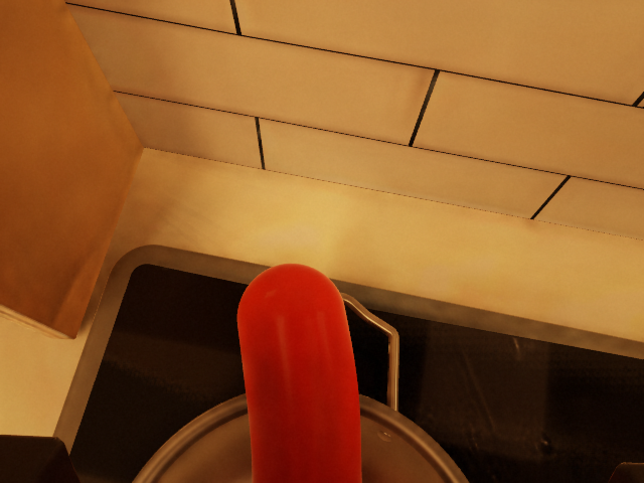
<question>Please determine how far apart the spot at pixel [571, 159] and the red toy sausage at [309, 422] are. Give it in millimetres.</question>
<answer>107 millimetres.</answer>
<question>Give me the range from the camera to the spot at pixel [11, 168]. Give it in millimetres.</question>
<answer>137 millimetres.</answer>
<question>Estimate the true distance between the spot at pixel [489, 322] and the spot at pixel [465, 19]. Give it in millimetres.</question>
<answer>101 millimetres.</answer>
<question>What distance separates the red toy sausage at [309, 422] from the camera? Give it in millimetres.</question>
<answer>124 millimetres.</answer>
<question>Next, the distance between the spot at pixel [636, 334] and the spot at pixel [108, 253]. Give it in millimetres.</question>
<answer>182 millimetres.</answer>
<question>Can you tell how far the spot at pixel [108, 253] is from the camera? Give it in millimetres.</question>
<answer>200 millimetres.</answer>
<question>Camera distance of the spot at pixel [489, 322]? Give it in millimetres.</question>
<answer>188 millimetres.</answer>
